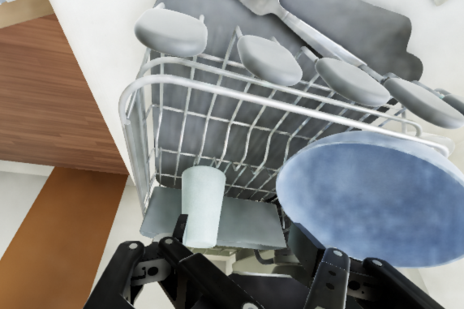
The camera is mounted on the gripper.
> In the end effector frame, what up/down move lines me up with the spot at pixel <243, 225>?
12.4 cm down
> What distance is the spot at pixel <242, 0> from the robot's fingertips?
19.4 cm
> How far laterally do the gripper fingers have to travel to be aligned with the spot at pixel <243, 225>?
5.7 cm to the right
> Moving forward 35 cm along where it's aimed, does the hand stay short of the spot at pixel <243, 225>? (yes/no)
no
